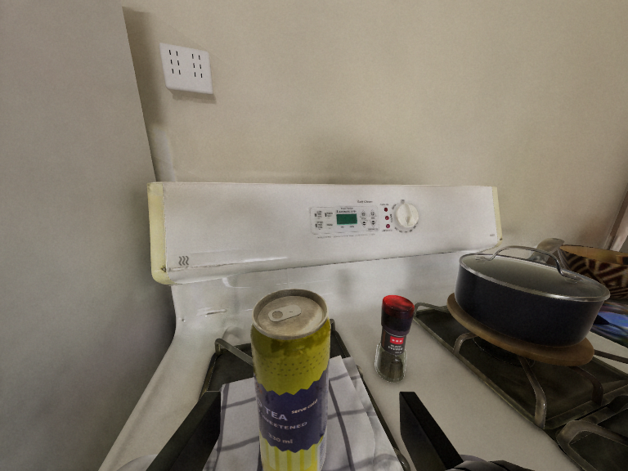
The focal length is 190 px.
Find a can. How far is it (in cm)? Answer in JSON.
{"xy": [293, 379], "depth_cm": 11.7}
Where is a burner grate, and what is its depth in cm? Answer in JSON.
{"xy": [568, 431], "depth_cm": 20.7}
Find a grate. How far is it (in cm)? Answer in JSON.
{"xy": [588, 406], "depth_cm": 24.3}
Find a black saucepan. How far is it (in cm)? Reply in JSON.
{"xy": [542, 312], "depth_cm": 26.2}
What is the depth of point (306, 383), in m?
0.12
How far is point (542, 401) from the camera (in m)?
0.23
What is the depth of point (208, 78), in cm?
41.9
